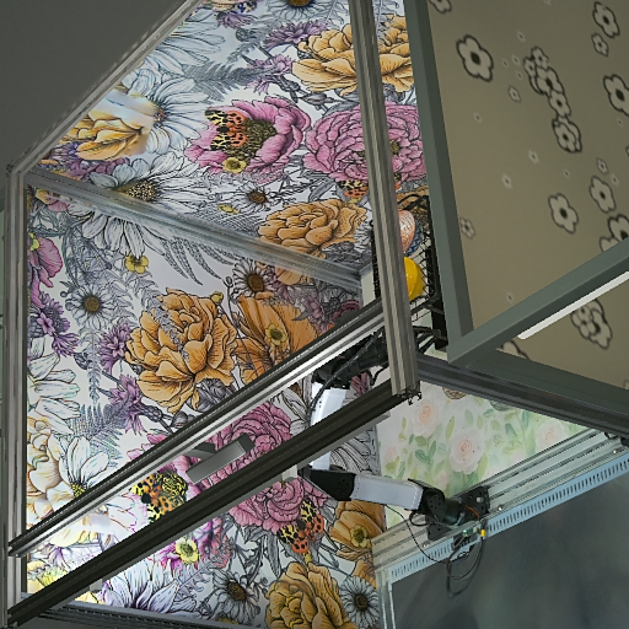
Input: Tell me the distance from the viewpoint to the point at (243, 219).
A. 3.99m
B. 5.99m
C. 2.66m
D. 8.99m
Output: A
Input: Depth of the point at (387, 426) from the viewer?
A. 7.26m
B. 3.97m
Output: B
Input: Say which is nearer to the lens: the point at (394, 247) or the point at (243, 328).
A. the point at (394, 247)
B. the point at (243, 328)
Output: A
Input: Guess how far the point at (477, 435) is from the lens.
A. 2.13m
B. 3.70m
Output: B
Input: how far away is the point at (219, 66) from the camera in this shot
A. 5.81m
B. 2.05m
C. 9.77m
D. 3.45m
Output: D
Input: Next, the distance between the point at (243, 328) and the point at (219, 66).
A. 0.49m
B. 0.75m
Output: B
